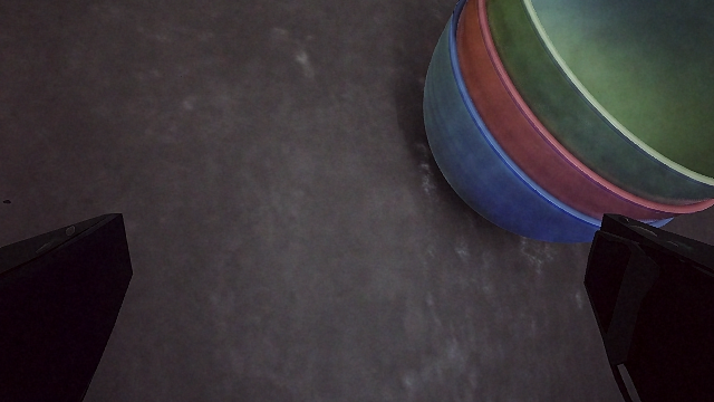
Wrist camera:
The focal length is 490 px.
1. Given 0.3 m, is the blue bowl at pixel (508, 206) nearer the camera than that? Reply YES or NO.
YES
2. nearer the camera? the orange-pink bowl at pixel (495, 106) or the spot at (273, 182)
The orange-pink bowl at pixel (495, 106)
3. Depth estimate for the spot at (589, 74), please.
0.278 m
